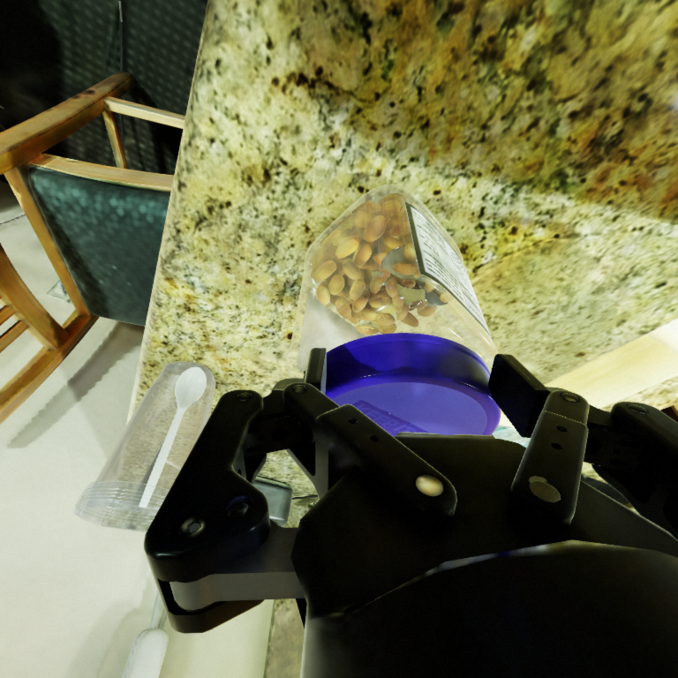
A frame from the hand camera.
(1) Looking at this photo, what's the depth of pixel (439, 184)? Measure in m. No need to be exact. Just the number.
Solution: 0.25
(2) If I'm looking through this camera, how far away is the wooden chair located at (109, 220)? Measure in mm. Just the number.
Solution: 649
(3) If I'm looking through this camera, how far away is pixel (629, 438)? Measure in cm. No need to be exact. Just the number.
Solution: 11
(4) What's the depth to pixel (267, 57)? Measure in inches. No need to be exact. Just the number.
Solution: 8
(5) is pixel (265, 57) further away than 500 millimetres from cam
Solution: No.
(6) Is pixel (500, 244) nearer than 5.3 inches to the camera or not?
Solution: No.
